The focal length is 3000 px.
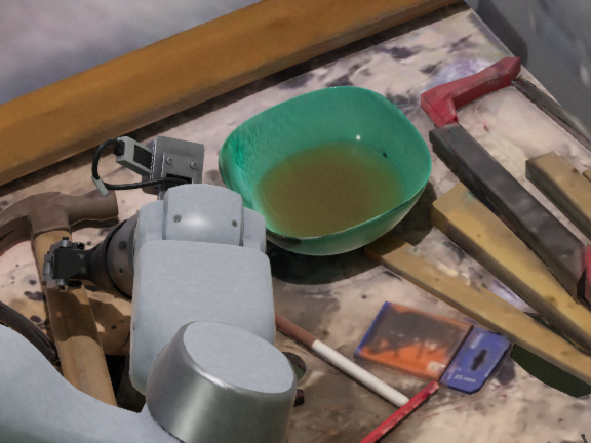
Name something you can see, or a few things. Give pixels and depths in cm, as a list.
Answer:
- green bowl [302, 159]: 261.5 cm
- long orange plank [250, 47]: 269.3 cm

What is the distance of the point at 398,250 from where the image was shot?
254.1 centimetres

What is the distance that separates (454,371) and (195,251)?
15.25 inches

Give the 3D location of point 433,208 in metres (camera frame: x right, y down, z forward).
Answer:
(0.117, -0.011, 2.557)

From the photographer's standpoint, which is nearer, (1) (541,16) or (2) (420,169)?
(2) (420,169)

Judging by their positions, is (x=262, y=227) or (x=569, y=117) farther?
(x=569, y=117)

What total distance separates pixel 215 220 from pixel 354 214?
0.37m

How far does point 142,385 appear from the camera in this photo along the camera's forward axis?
2.04m

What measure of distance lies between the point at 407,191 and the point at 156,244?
476 mm

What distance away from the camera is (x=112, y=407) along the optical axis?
1.88 metres

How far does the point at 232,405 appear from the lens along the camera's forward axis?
6.093 feet

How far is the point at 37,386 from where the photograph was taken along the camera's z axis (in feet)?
6.03

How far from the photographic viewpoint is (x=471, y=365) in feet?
8.04

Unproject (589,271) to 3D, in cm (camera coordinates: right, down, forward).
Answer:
(24.0, 4.1, 245.5)

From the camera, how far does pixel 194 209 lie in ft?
7.25

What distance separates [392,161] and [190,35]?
0.24 metres

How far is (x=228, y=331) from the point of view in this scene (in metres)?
1.93

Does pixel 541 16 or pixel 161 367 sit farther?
pixel 541 16
